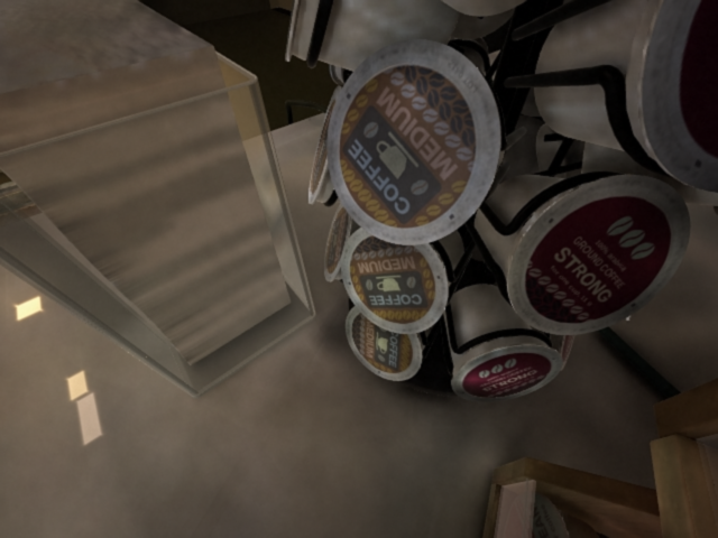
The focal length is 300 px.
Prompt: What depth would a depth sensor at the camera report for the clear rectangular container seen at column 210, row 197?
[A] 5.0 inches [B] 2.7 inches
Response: A

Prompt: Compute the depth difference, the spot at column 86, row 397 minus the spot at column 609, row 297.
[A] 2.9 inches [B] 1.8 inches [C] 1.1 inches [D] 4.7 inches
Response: D

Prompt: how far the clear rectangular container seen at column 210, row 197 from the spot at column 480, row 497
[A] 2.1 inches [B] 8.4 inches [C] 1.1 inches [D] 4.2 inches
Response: B

